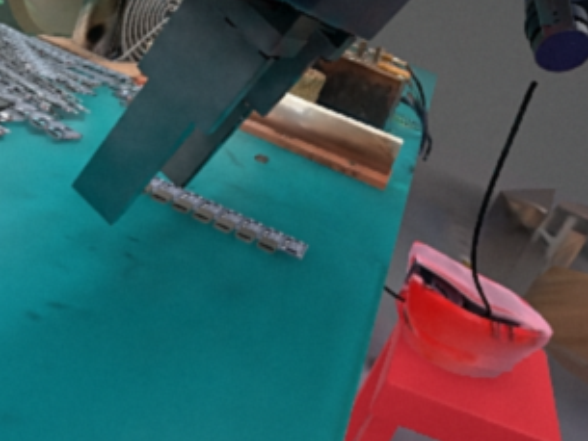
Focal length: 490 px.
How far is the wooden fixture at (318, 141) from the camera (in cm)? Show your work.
Actual span ≈ 4.3 cm
Opposite edges: (311, 159), (331, 111)
Span in the image = √((331 - 311)² + (159 - 111)²) = 52 px
Distance from the camera = focal length × actual span / span in the image = 490 × 4.3 / 52 = 40.5 cm
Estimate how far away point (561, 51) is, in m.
0.672
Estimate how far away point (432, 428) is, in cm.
63.6
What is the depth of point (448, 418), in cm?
63.0
